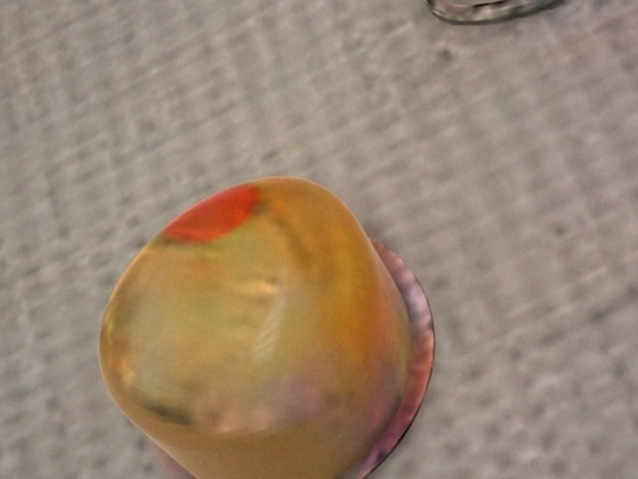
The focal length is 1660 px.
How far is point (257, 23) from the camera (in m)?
0.50
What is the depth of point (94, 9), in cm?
53.6
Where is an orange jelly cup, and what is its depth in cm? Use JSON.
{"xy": [314, 352], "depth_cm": 38.3}
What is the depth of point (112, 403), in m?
0.45
